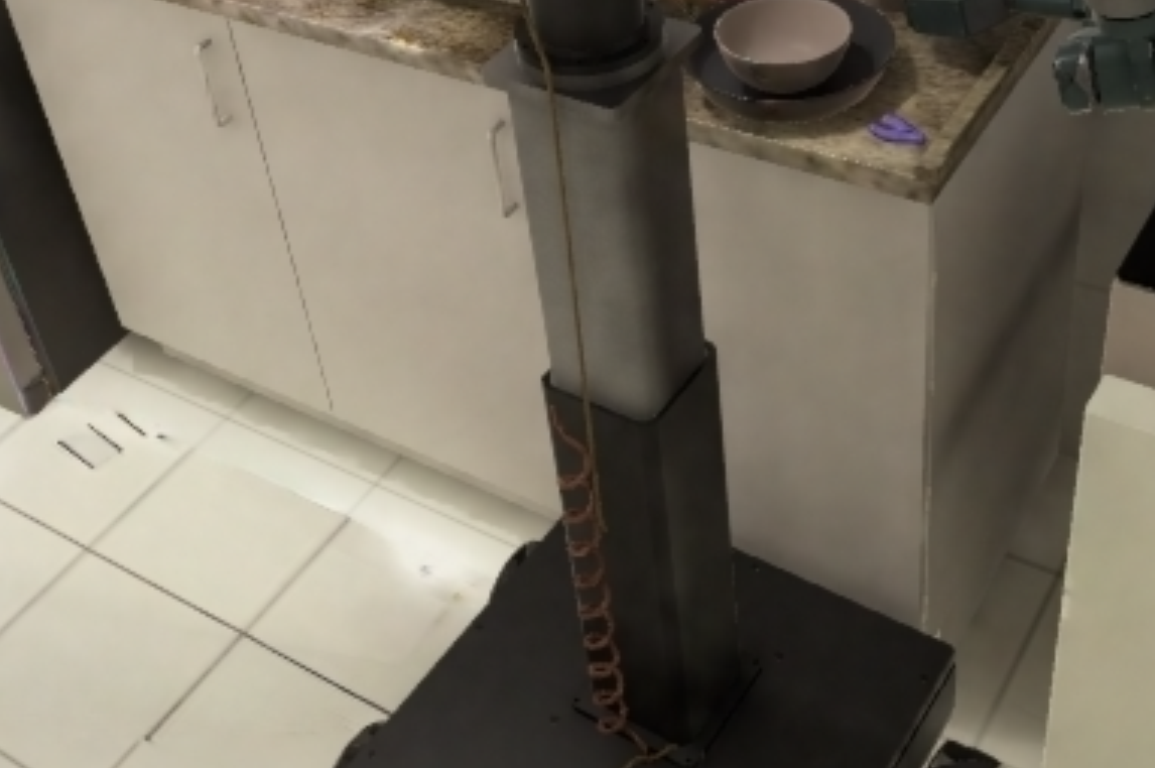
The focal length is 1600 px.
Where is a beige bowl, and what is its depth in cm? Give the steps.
Location: (799, 40)
Edge pixels: (717, 43), (849, 43)
Apparent span = 849 - 717 = 132 px
Real span: about 15.2 cm
Distance = focal length * real span / apparent span = 1600 * 15.2 / 132 = 184.2 cm
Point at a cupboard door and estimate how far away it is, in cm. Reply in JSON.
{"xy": [113, 113], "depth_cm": 250.0}
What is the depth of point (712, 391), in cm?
166.8
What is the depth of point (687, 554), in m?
1.728
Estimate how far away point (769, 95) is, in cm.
174.9
